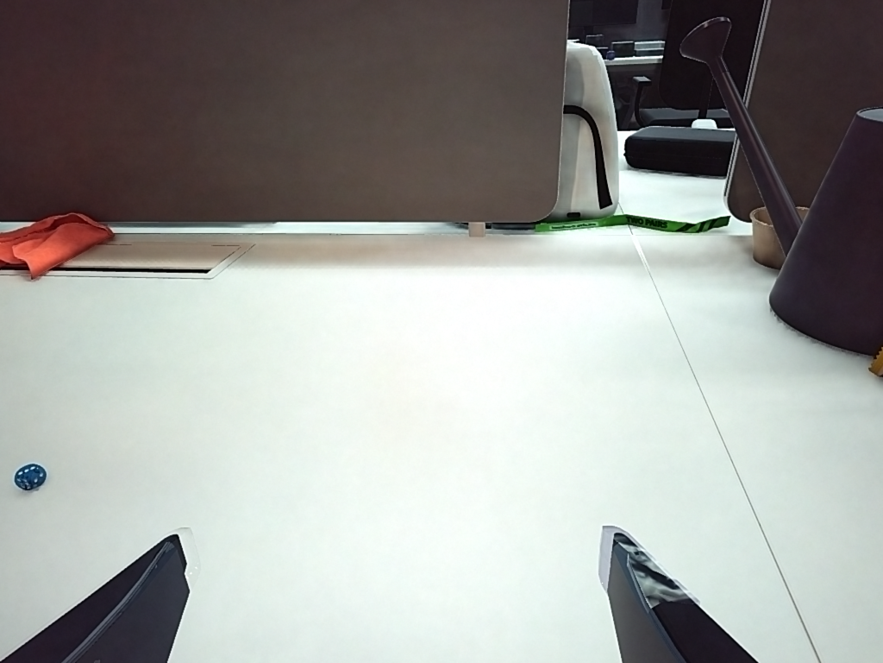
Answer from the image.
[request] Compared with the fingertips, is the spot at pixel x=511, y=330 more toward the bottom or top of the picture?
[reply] top
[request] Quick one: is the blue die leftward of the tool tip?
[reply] yes
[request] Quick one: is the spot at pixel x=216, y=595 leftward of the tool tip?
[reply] yes
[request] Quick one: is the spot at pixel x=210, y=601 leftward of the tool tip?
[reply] yes
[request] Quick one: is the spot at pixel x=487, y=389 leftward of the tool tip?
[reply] no
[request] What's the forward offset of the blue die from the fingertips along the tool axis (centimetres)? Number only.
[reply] 20.0
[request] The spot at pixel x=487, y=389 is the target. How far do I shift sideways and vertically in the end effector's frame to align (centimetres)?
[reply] 4.1 to the right and 13.3 down
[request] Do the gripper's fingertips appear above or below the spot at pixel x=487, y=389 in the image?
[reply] below
